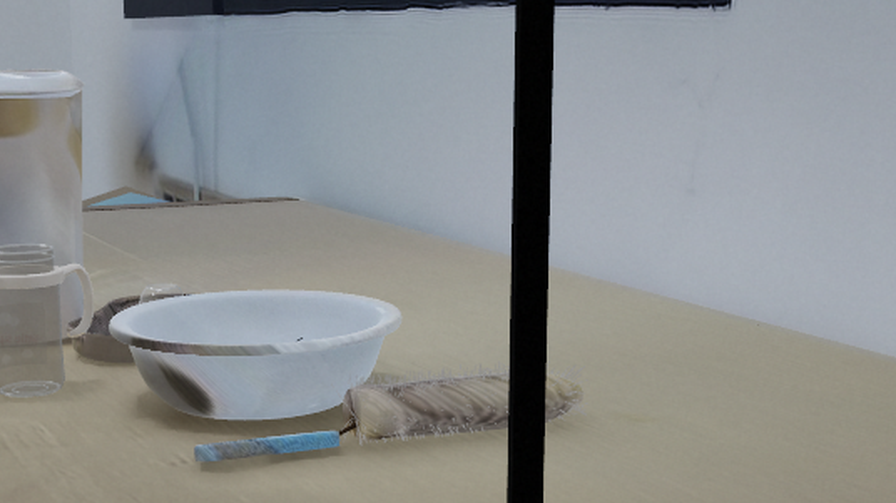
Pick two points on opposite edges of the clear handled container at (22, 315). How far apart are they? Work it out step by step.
True size ≈ 11.2 cm
Edges: (22, 243), (22, 397)
Size in pixels = 397 - 243 = 154 px
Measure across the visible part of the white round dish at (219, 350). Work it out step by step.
True size ≈ 16.4 cm
Edges: (132, 355), (377, 355)
Size in pixels = 377 - 132 = 245 px
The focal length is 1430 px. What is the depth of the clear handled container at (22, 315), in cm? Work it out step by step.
Distance from the camera = focal length · true size / size in pixels = 1430 · 11.2 / 154 = 104.0 cm
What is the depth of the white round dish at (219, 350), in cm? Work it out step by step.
Distance from the camera = focal length · true size / size in pixels = 1430 · 16.4 / 245 = 95.7 cm
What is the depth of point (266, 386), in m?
0.92
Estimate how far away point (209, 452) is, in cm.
83.8
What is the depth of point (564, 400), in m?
0.93
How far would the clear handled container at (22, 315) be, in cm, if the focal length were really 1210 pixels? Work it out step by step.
Distance from the camera = focal length · true size / size in pixels = 1210 · 11.2 / 154 = 88.0 cm
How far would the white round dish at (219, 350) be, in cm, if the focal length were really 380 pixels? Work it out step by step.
Distance from the camera = focal length · true size / size in pixels = 380 · 16.4 / 245 = 25.4 cm
